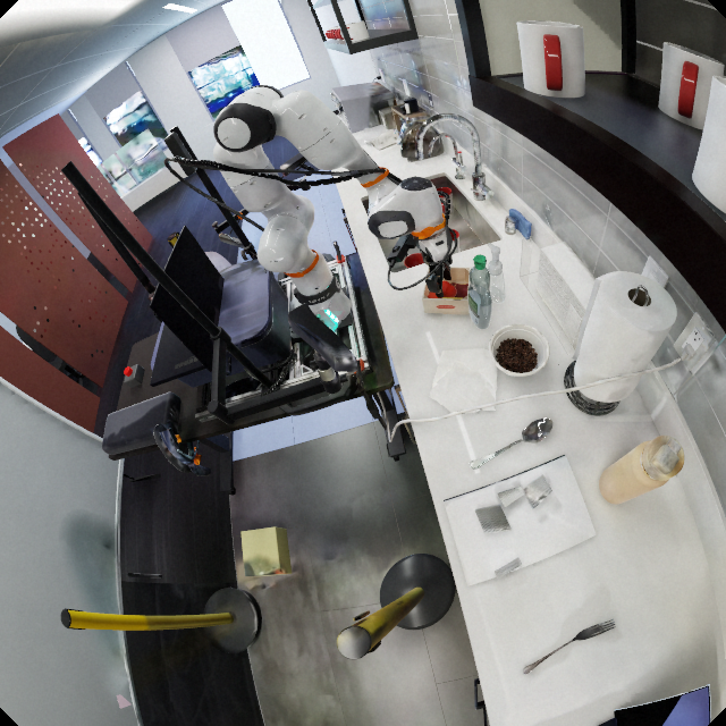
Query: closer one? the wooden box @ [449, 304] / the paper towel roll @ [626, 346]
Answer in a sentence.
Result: I'd say the paper towel roll.
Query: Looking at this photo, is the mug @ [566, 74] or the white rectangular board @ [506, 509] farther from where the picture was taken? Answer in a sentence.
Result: The white rectangular board is more distant.
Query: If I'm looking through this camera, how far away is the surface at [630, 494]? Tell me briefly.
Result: Around 48.9 centimeters.
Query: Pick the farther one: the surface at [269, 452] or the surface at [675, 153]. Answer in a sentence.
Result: The surface at [269, 452] is further.
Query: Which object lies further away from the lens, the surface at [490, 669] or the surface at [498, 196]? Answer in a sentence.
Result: The surface at [498, 196] lies farther out.
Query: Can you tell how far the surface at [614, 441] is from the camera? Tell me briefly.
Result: Approximately 64.6 centimeters.
